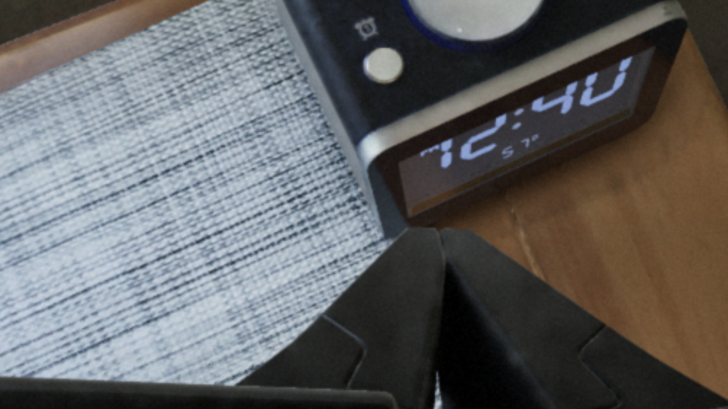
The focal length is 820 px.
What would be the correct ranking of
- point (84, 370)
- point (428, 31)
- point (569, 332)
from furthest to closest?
point (84, 370) → point (428, 31) → point (569, 332)

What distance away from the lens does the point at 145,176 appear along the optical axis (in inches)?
11.10

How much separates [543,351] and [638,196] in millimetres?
224

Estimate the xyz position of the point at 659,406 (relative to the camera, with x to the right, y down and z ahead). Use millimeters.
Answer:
(22, 15, 61)

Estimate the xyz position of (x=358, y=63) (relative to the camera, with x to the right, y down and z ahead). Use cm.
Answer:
(-0.1, -3.8, 22.3)

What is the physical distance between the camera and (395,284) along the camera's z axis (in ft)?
0.28

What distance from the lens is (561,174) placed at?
28.1 centimetres

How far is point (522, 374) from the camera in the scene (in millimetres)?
67

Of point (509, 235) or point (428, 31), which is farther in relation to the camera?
point (509, 235)

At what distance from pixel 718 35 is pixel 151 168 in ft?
2.11

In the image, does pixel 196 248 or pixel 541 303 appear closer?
pixel 541 303

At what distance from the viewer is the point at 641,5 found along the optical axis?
22.4cm

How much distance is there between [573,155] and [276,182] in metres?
0.10

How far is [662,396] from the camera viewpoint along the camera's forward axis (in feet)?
0.20

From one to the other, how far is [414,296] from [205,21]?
0.23 meters

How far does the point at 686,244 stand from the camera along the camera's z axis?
10.86 inches

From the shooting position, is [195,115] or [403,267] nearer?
[403,267]

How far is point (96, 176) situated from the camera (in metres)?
0.28

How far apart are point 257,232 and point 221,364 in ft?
0.15

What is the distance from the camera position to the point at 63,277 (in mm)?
276

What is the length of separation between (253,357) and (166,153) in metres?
0.08

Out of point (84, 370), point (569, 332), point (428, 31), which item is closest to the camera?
point (569, 332)

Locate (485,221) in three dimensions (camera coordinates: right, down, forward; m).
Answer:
(0.041, 0.006, 0.281)
